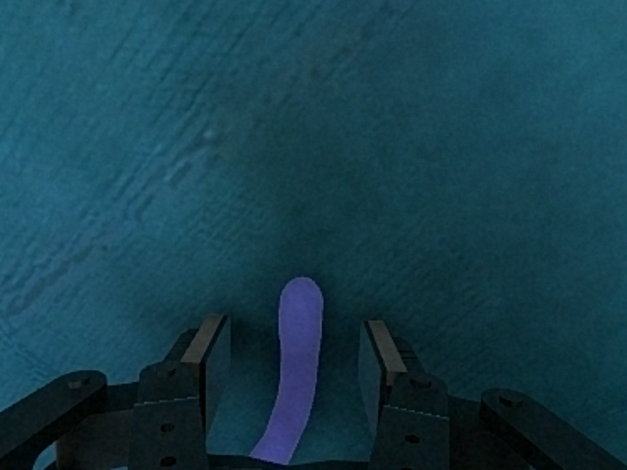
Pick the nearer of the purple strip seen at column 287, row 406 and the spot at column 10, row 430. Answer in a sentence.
The nearer to the camera, of the purple strip seen at column 287, row 406 and the spot at column 10, row 430, is the spot at column 10, row 430.
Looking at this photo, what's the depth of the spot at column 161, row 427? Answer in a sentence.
The z-distance from the camera to the spot at column 161, row 427 is 3.2 inches.
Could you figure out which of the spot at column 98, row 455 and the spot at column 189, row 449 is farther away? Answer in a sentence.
In this photo, of the spot at column 98, row 455 and the spot at column 189, row 449, the more distant one is the spot at column 98, row 455.
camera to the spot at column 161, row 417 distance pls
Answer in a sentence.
The spot at column 161, row 417 lies at roughly 3.2 inches from the camera.
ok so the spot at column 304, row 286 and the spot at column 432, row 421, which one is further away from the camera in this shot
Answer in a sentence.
In this photo, of the spot at column 304, row 286 and the spot at column 432, row 421, the more distant one is the spot at column 304, row 286.
